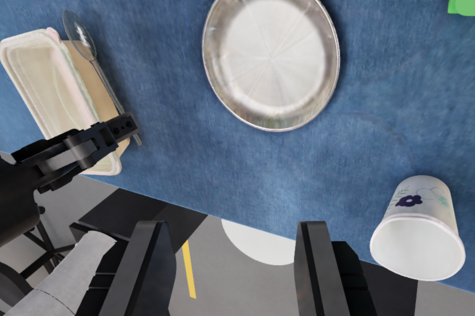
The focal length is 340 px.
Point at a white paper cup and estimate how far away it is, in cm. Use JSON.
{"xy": [425, 215], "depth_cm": 27.0}
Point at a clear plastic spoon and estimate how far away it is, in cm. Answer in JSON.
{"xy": [70, 23], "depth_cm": 30.6}
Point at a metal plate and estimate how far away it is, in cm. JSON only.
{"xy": [283, 73], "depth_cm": 33.2}
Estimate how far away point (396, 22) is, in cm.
27.0
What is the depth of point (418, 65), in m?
0.281
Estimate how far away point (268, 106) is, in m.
0.359
